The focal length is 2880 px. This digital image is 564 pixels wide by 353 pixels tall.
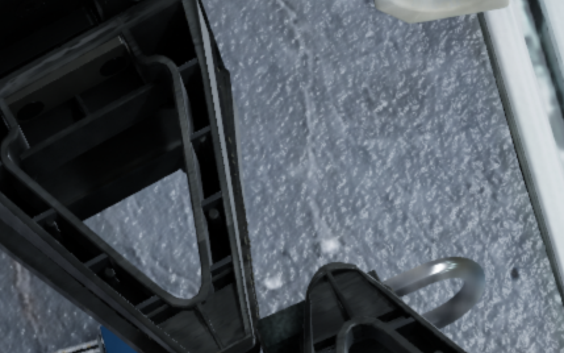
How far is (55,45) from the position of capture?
621 millimetres

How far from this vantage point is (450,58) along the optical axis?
909 millimetres

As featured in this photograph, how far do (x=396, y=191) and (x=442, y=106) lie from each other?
33 millimetres

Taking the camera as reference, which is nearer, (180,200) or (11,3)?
(11,3)

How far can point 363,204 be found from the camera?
88.9 centimetres

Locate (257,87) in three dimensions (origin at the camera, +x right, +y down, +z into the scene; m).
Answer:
(-0.008, -0.028, 0.906)

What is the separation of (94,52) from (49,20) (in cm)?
1.3

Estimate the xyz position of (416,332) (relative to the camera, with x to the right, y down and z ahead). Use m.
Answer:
(0.028, 0.033, 0.607)

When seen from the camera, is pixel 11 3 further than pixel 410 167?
No

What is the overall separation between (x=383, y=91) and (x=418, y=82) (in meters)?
0.012

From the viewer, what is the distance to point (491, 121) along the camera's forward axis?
0.900 meters

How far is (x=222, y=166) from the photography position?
0.618m

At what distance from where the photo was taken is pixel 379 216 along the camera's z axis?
88.8cm

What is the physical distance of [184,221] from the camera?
0.888m

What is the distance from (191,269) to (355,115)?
2.85 inches

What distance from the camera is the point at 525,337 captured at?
871mm
